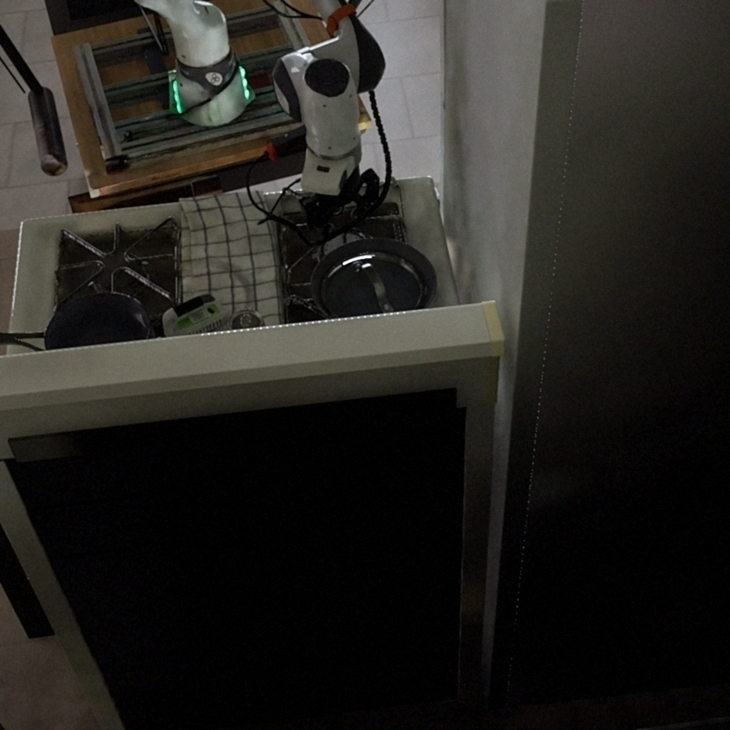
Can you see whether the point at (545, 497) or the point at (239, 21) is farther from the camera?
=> the point at (239, 21)
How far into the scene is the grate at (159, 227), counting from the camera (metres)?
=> 2.18 metres
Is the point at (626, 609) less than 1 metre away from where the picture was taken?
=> nope
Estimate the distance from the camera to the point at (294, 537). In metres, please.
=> 2.02 metres
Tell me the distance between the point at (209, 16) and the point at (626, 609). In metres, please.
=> 1.40 metres
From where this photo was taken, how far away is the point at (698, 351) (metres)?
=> 1.71 metres
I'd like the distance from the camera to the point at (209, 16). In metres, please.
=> 2.46 metres
